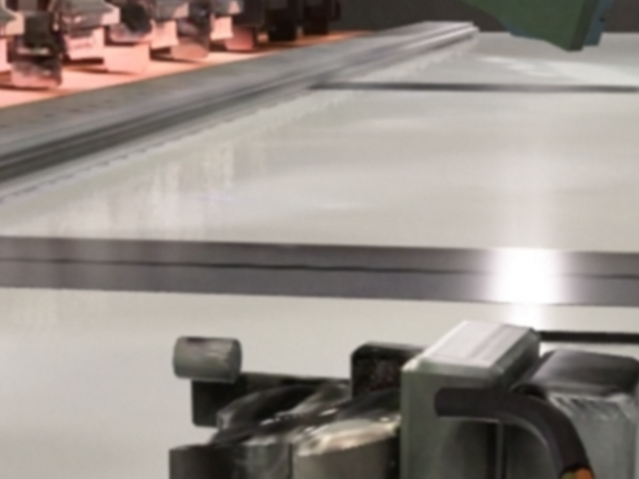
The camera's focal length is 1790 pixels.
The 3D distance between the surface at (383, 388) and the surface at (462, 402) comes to 5.2cm.
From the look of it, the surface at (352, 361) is 33.3cm from the camera.
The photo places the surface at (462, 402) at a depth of 28.0cm.
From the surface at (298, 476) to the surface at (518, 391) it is 4.1cm.
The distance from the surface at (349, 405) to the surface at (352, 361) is 0.9cm.
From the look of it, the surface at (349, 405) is 32.8cm from the camera.
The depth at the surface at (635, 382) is 30.3cm.
